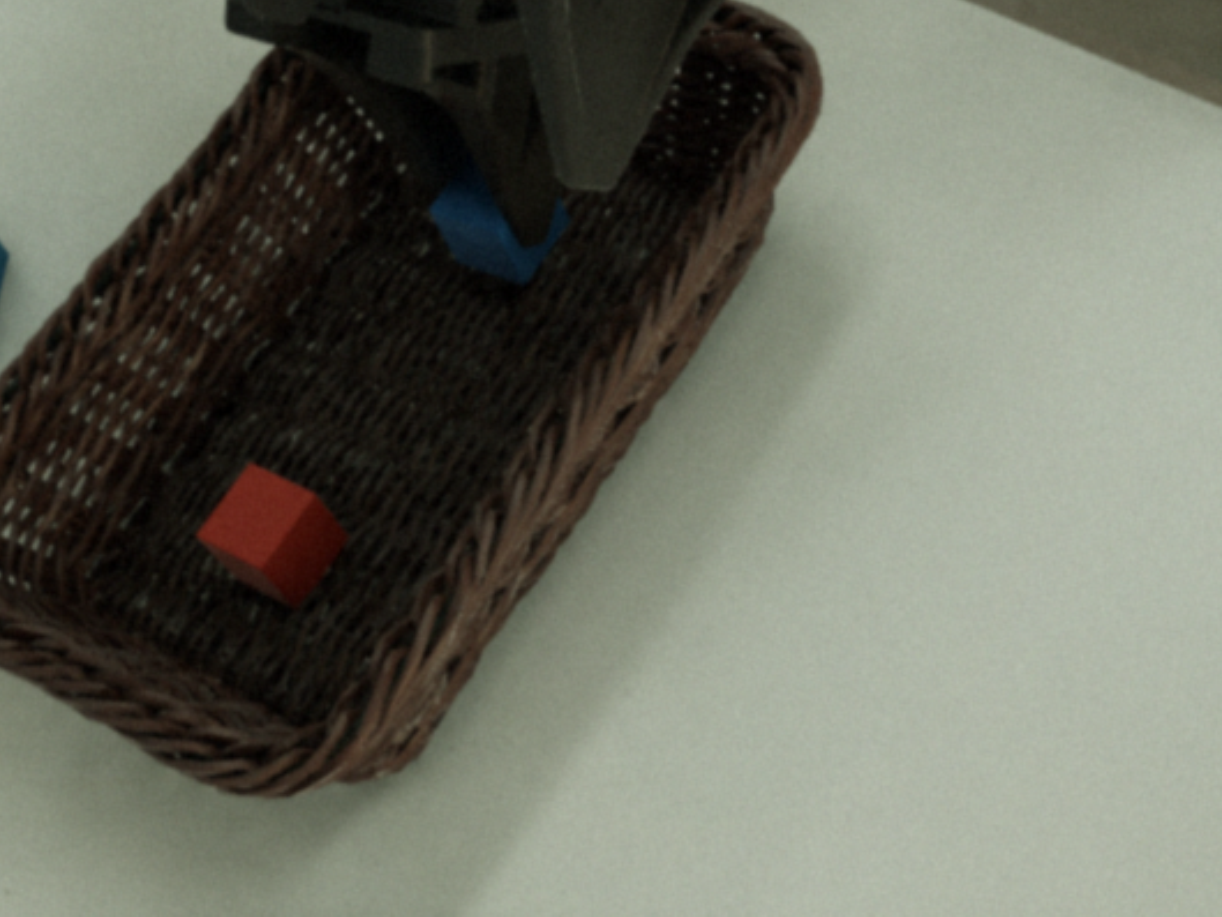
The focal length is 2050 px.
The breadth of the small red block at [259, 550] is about 39 mm.
